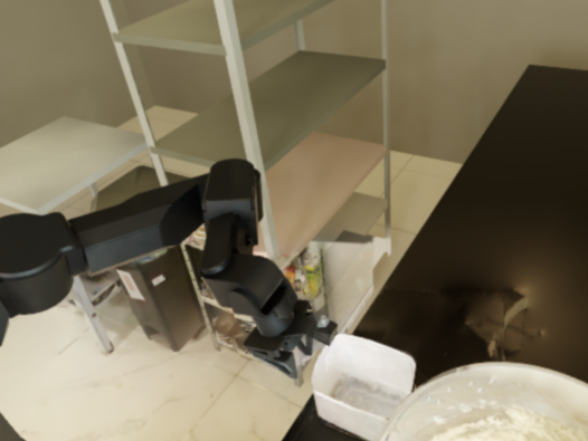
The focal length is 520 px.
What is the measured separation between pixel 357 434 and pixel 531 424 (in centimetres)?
29.6

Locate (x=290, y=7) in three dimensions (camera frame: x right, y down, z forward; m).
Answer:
(-0.009, -0.612, 1.514)

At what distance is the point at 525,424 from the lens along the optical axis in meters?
0.844

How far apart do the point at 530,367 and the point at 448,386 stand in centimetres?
12.8

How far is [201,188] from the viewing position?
3.129 ft

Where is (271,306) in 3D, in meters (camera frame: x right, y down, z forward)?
(-0.032, 0.122, 0.730)

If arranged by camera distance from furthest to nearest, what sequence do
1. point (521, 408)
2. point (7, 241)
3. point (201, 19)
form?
point (201, 19) > point (521, 408) > point (7, 241)

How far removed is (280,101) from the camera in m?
1.862

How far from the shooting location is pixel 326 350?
928mm

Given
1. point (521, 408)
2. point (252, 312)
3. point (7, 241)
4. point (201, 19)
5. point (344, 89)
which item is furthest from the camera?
point (344, 89)

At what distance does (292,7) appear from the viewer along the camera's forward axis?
1.511 meters

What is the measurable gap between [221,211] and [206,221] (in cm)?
3.3

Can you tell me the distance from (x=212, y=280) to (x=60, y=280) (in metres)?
0.252

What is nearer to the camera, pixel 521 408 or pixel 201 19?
pixel 521 408

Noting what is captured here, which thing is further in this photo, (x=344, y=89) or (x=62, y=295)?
(x=344, y=89)

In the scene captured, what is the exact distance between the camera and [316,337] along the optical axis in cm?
71.8

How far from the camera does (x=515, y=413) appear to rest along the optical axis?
2.747 ft

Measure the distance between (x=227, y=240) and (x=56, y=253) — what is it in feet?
0.804

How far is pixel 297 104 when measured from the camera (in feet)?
5.979

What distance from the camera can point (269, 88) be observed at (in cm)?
196.4

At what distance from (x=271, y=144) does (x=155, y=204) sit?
0.762m

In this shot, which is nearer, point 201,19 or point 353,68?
point 201,19

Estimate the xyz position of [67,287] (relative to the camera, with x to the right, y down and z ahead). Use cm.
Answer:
(-35.5, 10.6, 84.0)
